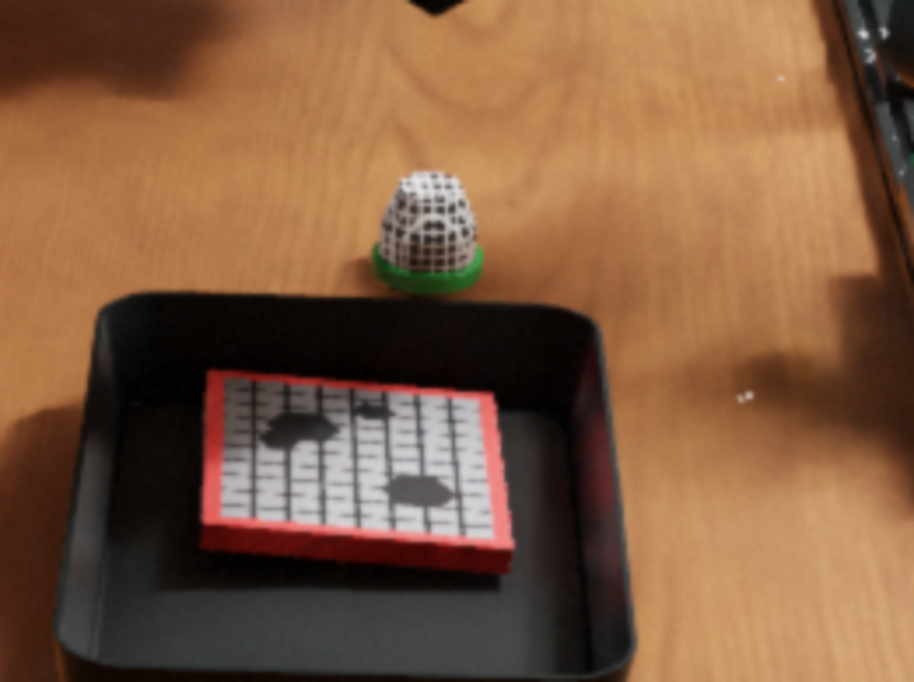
1. how far between the red-edged grid tile near (271, 470) and the thimble near (446, 250)
Report lengths in metres.
0.21 meters
2. Would the thimble go between two walls 0.071 meters apart?
yes
3. Say the depth of the thimble. Report lengths in metres.
1.51 meters
